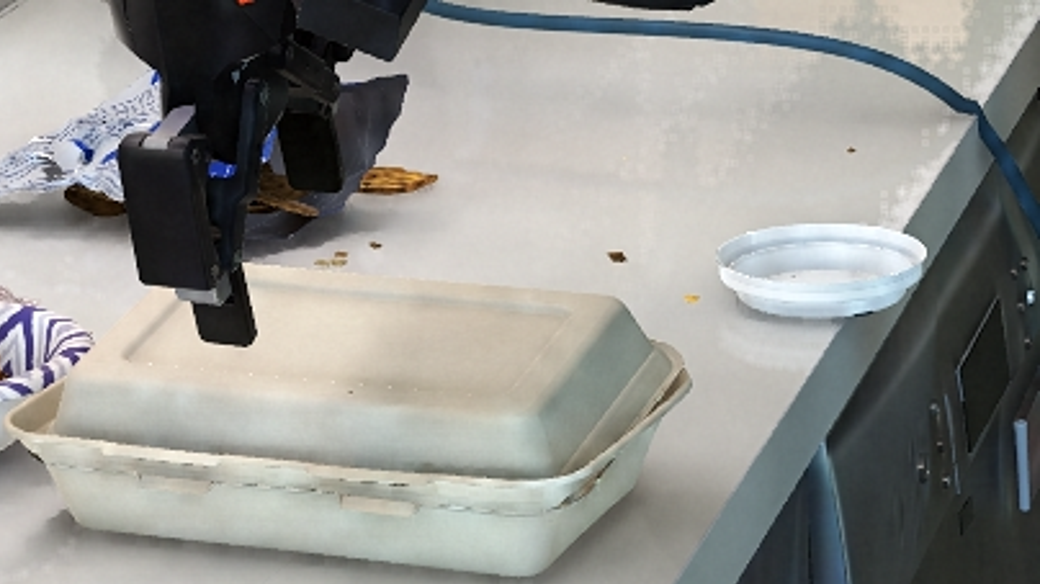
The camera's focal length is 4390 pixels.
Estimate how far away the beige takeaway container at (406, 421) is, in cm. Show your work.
Actual size ~ 23.5 cm
Endpoints: (44, 390), (651, 443)
Apparent size = sqrt((651 - 44)**2 + (443 - 390)**2) = 609 px
Distance from the camera = focal length * actual size / apparent size = 4390 * 23.5 / 609 = 169.4 cm
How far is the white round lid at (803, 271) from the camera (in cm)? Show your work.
Actual size ~ 8.7 cm
Endpoints: (720, 271), (920, 271)
Apparent size = 920 - 720 = 200 px
Distance from the camera = focal length * actual size / apparent size = 4390 * 8.7 / 200 = 191.0 cm
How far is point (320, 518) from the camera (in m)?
1.638
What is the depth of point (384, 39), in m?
1.463
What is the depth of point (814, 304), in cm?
190.1
